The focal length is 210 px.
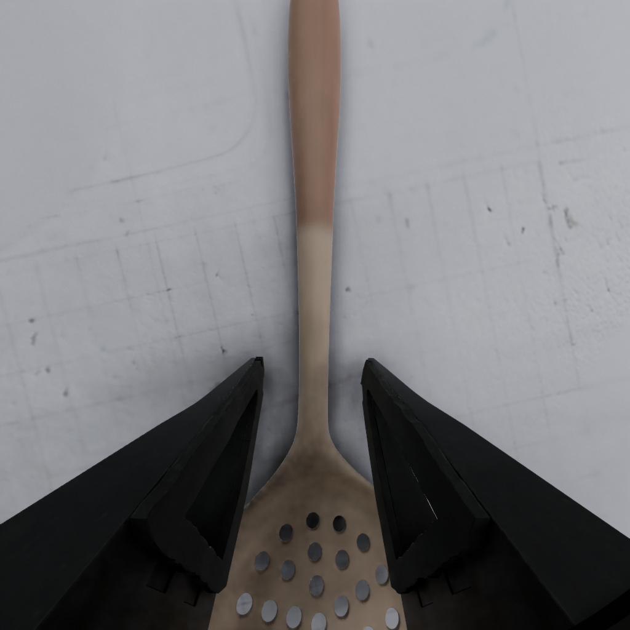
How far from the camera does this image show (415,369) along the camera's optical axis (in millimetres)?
110

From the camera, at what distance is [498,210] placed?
109mm

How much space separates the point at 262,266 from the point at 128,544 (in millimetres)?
95

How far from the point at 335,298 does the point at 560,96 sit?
0.152m

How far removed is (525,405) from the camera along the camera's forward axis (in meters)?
0.112

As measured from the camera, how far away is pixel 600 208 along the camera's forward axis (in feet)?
0.362

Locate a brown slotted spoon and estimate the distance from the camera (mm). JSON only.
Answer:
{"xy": [311, 117], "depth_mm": 87}

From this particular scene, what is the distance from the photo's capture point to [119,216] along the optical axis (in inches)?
4.08

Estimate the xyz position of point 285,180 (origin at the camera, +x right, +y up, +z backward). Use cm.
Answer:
(-1.5, 6.6, -10.5)

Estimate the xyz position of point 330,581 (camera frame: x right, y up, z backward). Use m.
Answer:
(0.007, -0.116, -0.093)

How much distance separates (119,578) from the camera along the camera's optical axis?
31 millimetres

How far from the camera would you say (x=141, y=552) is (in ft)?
0.113

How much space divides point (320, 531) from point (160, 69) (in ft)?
0.763

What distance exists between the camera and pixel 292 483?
99 millimetres

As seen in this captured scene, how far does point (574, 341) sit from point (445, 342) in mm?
69
